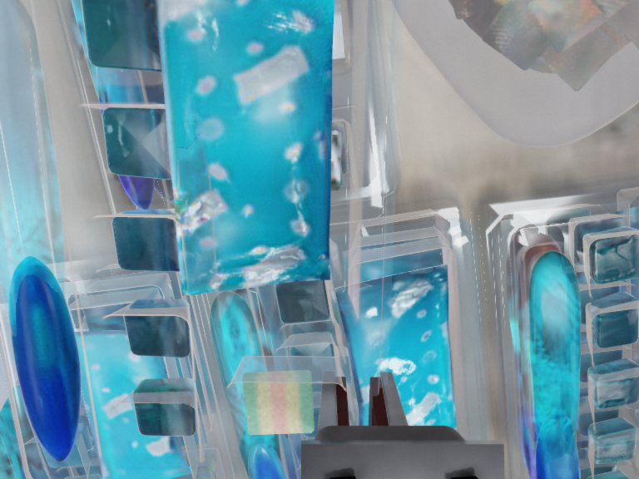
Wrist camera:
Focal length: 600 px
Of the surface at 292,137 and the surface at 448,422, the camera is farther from the surface at 448,422.
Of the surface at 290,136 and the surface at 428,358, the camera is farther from the surface at 428,358.
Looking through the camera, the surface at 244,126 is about 14 cm away.
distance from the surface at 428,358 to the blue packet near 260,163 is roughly 12 cm
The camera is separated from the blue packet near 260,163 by 15 cm.
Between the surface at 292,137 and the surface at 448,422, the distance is 15 cm.
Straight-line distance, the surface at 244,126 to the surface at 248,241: 3 cm.
